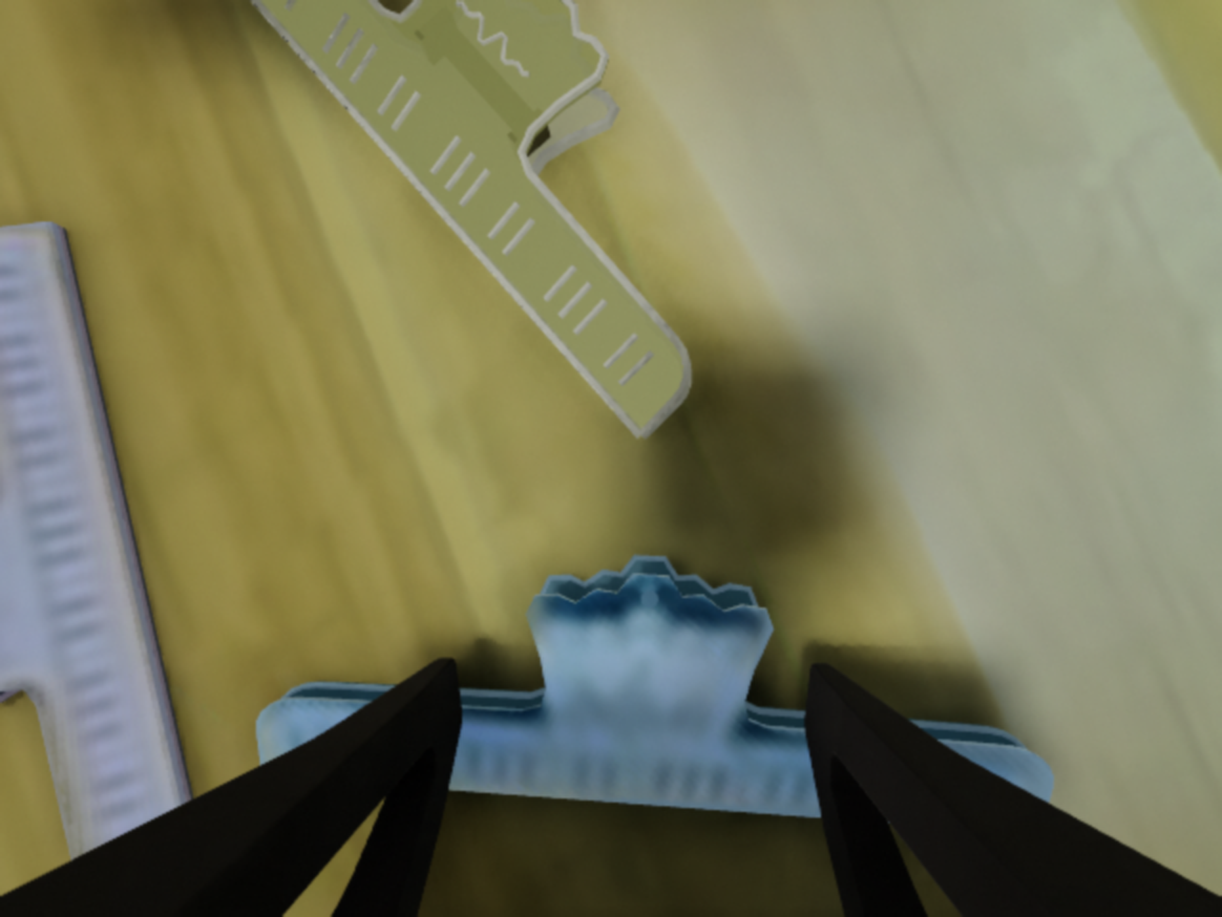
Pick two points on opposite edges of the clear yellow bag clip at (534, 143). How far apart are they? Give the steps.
True span ≈ 4.1 cm
Edge pixels: (446, 221), (597, 88)
Apparent span = sqrt((597 - 446)^2 + (221 - 88)^2) = 201 px
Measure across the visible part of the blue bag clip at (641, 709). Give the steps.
True span ≈ 4.6 cm
Edge pixels: (634, 804), (653, 556)
Apparent span = sqrt((653 - 634)^2 + (804 - 556)^2) = 249 px
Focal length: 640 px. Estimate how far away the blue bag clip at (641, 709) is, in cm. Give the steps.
Depth = focal length * true span / apparent span = 640 * 4.6 / 249 = 11.8 cm
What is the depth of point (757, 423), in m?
0.126
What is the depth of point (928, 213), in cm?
12.7
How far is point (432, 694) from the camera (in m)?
0.099
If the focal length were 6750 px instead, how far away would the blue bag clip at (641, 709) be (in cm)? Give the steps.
Depth = focal length * true span / apparent span = 6750 * 4.6 / 249 = 124.7 cm
